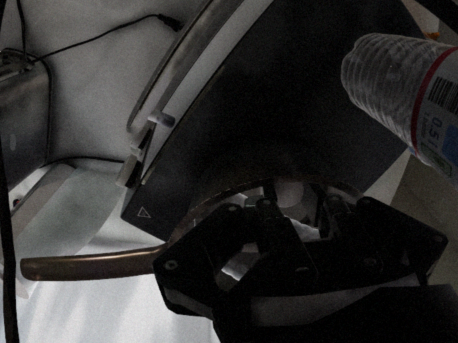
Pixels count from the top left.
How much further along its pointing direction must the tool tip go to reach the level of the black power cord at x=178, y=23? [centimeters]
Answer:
18 cm.
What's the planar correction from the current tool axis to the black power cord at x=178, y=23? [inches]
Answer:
Left by 5 in, up by 6 in.
